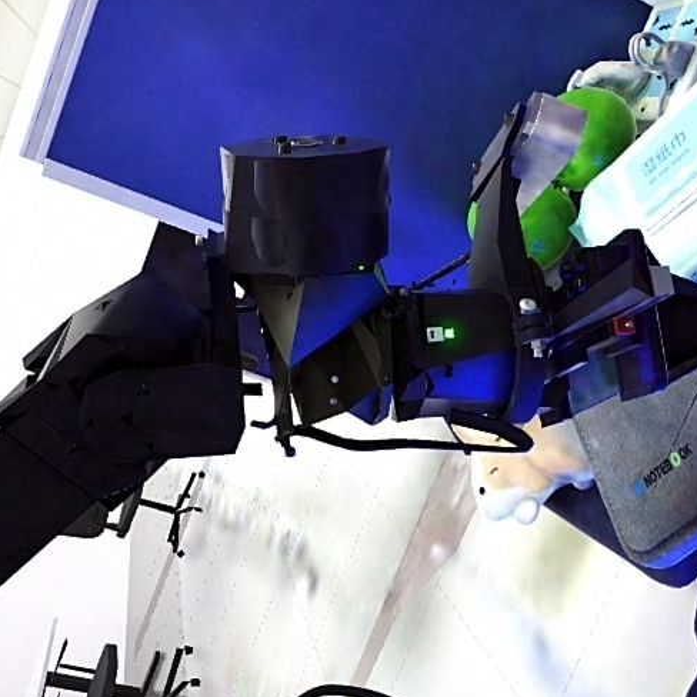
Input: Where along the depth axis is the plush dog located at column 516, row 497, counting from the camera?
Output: It's 98.6 cm away.
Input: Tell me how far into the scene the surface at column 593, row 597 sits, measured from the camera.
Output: Somewhere near 156.2 cm.
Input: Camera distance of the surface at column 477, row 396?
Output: It's about 29.6 cm away.
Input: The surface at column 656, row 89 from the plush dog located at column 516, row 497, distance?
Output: Around 57.0 cm.
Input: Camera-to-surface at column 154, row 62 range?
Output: I'd say 55.2 cm.
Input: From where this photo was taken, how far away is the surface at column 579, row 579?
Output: The surface at column 579, row 579 sits about 161.7 cm away.
